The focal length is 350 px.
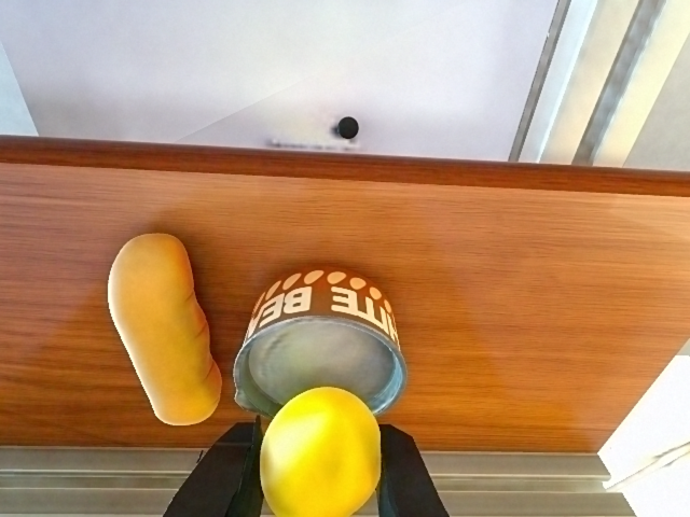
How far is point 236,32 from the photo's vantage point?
0.133 m

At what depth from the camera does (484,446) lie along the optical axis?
22.2 centimetres

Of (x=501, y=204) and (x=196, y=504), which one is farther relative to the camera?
(x=501, y=204)

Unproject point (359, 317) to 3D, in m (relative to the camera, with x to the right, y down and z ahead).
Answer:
(0.005, 0.021, 0.123)

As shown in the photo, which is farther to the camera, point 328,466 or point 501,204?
point 501,204

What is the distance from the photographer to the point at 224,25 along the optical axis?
0.132m

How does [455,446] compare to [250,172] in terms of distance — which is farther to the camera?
[455,446]

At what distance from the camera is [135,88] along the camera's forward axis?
143mm

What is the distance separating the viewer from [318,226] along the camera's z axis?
0.441 feet

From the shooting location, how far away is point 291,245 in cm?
13.9

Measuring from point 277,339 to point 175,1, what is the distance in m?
0.130

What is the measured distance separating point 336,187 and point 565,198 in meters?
0.085

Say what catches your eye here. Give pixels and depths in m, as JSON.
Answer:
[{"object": "bread", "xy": [150, 310], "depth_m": 0.116}, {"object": "yellow lemon", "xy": [321, 478], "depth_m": 0.094}, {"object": "food can", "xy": [340, 292], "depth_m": 0.130}]

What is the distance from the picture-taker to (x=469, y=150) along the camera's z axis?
159mm

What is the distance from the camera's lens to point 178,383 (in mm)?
137

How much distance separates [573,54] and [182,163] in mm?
142

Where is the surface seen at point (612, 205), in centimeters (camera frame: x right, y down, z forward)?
(10.1, -2.0, 13.2)

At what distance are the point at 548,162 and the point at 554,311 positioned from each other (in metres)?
0.068
